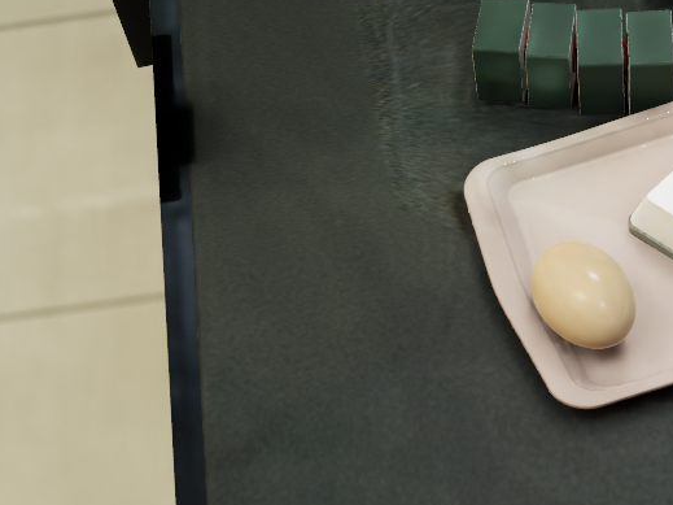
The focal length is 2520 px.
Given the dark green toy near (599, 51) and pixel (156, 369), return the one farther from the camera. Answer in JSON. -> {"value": "pixel (156, 369)"}
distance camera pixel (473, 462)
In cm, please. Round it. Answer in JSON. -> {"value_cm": 109}
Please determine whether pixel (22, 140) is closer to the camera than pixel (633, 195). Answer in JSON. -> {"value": false}
